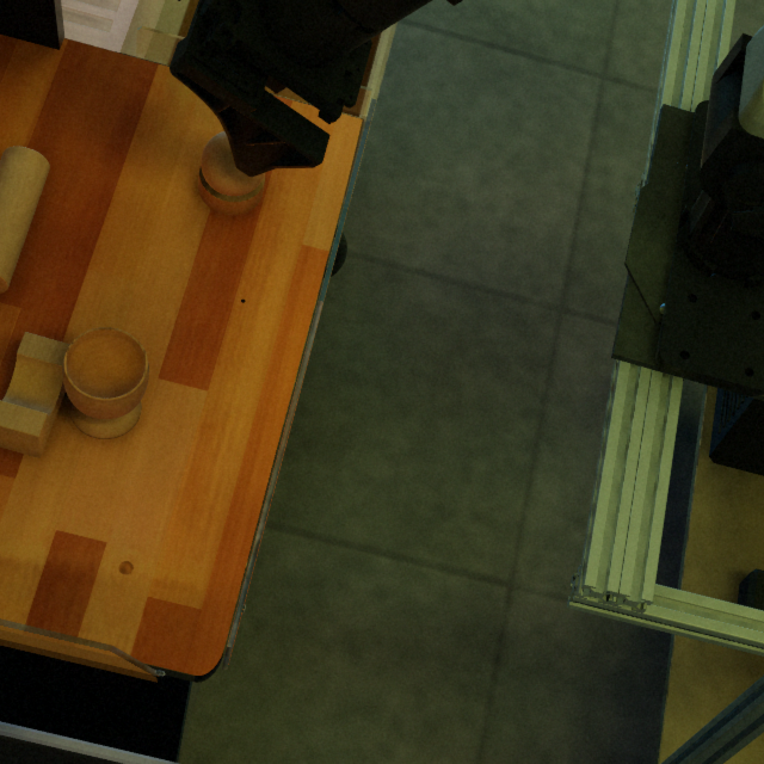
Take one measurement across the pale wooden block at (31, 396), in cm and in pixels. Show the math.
True size ≈ 6.7 cm
Edges: (11, 449), (53, 339)
Size in pixels = √((53 - 11)² + (449 - 339)²) = 118 px
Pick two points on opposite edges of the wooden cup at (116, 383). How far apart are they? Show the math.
True size ≈ 4.6 cm
Edges: (63, 383), (147, 383)
Size in pixels = 147 - 63 = 84 px
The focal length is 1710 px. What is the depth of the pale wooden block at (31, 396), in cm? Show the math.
Depth = focal length · true size / size in pixels = 1710 · 6.7 / 118 = 97.1 cm
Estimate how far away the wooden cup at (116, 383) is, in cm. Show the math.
Depth = focal length · true size / size in pixels = 1710 · 4.6 / 84 = 93.6 cm
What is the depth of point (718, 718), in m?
1.147
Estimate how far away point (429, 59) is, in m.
1.845
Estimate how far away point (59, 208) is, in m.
1.056
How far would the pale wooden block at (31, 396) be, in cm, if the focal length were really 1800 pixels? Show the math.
Depth = focal length · true size / size in pixels = 1800 · 6.7 / 118 = 102.2 cm
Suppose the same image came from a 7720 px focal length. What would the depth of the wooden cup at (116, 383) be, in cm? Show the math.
Depth = focal length · true size / size in pixels = 7720 · 4.6 / 84 = 422.8 cm
